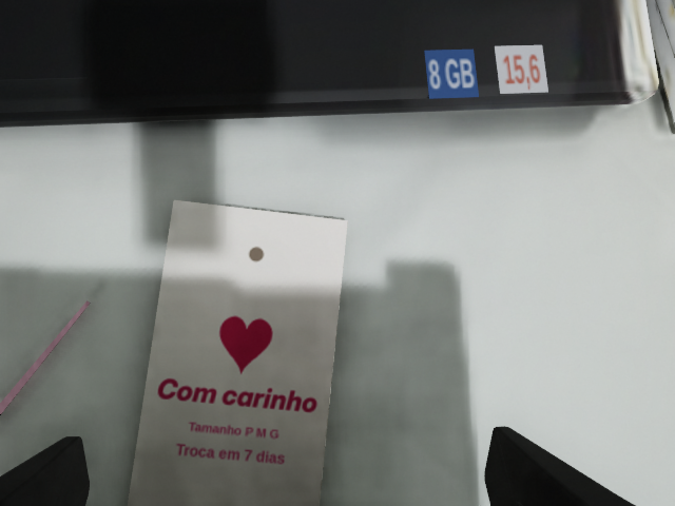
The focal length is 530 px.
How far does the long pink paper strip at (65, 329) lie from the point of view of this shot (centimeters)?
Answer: Close to 13.9 centimeters.
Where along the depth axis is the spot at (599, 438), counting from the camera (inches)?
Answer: 5.9 inches.
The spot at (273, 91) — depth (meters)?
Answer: Roughly 0.141 meters.
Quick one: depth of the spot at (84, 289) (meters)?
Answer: Looks like 0.143 meters.
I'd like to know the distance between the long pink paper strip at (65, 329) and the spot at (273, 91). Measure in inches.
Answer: The distance is about 3.3 inches.
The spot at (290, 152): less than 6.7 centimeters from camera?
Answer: No
